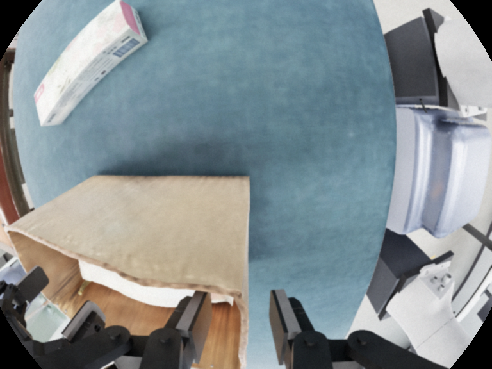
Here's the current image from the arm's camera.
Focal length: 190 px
| planar TCP move to the point at x=102, y=215 | 104 millimeters to the left, then 43 millimeters up |
| the point at x=98, y=298 alignment move from the gripper's centerline | 180 millimeters to the left, then 76 millimeters down |
| gripper advance to level with the point at x=118, y=287 | 49 millimeters |
| fingertip-to-point at x=118, y=287 lateral offset | 117 millimeters to the left |
| the point at x=102, y=215 depth along approach from the fingertips | 28 millimeters |
